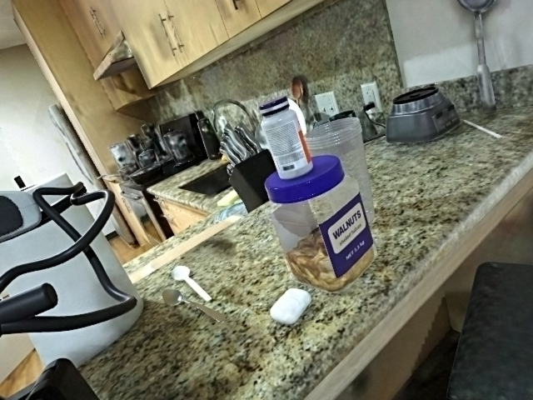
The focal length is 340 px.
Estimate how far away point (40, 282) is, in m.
0.512
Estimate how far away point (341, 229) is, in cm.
46.3
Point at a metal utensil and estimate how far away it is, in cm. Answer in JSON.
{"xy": [173, 299], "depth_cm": 62.4}
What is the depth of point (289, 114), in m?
0.437
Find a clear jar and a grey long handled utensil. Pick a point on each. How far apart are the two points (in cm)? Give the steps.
Clear jar: pixel (321, 244), depth ≈ 45.2 cm
Grey long handled utensil: pixel (484, 73), depth ≈ 90.8 cm
Gap across the image ≈ 64.6 cm
Depth gap = 90.8 - 45.2 = 45.6 cm
Straight-line distance = √(gap across the image² + depth gap²) = √(64.6² + 45.6²) = 79.1 cm
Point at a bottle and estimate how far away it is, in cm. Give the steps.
Pixel: (289, 161)
Edge pixels: (276, 112), (299, 177)
Size in pixels = √((299 - 276)² + (177 - 112)²) = 69 px
True size ≈ 9.1 cm
Depth = focal length · true size / size in pixels = 340 · 9.1 / 69 = 44.8 cm
